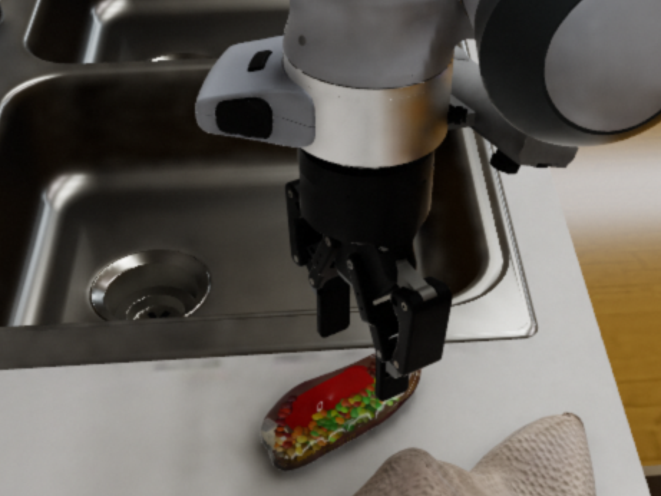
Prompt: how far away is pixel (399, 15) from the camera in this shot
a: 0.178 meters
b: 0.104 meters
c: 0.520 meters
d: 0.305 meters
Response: c

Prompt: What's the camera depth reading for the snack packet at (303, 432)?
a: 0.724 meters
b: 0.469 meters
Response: a

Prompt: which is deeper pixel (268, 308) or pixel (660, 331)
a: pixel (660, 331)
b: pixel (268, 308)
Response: a

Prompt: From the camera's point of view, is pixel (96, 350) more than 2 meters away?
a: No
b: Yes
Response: a

